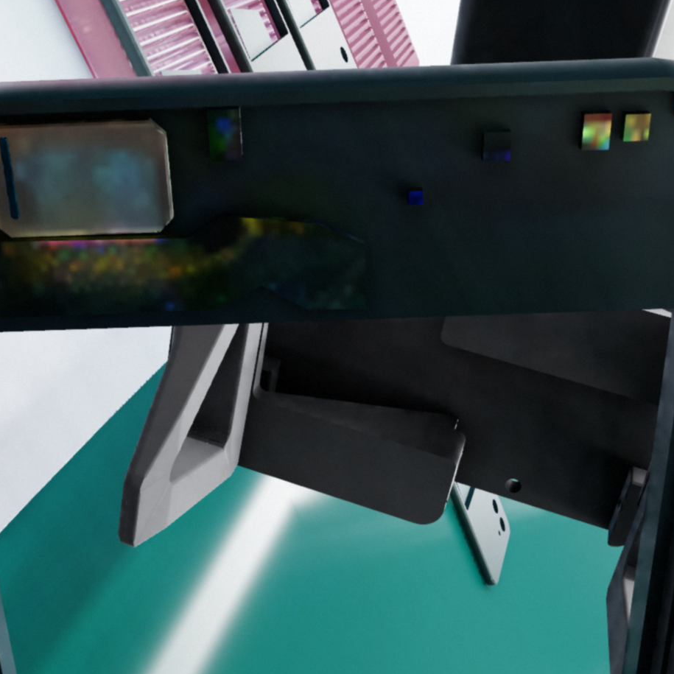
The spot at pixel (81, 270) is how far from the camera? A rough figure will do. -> Estimated at 0.09 meters.
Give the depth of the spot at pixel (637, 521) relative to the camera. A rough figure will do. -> Its depth is about 0.23 meters.
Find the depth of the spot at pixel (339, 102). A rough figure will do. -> Its depth is about 0.08 meters.
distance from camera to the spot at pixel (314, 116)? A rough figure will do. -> 0.09 meters, roughly.
